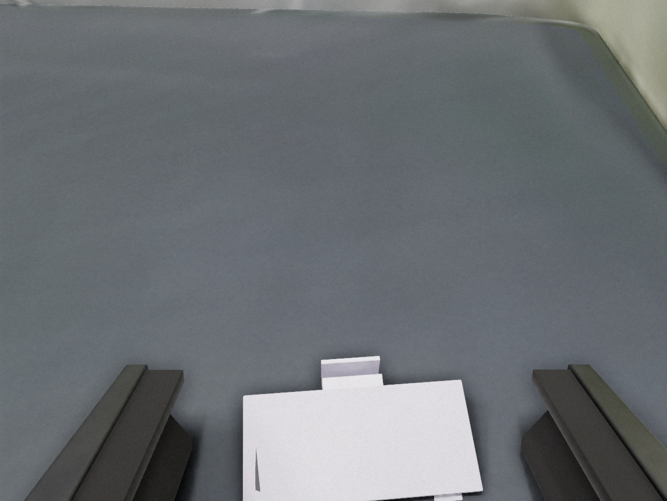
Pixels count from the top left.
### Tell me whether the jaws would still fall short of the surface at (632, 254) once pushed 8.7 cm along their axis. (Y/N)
N

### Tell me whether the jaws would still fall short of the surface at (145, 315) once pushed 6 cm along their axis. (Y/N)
N

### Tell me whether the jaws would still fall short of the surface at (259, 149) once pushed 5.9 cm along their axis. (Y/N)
Y

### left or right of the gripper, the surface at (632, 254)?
I'm going with right.

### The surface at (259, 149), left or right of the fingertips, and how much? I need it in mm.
Roughly 33 mm left.

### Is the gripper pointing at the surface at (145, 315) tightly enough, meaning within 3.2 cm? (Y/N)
N

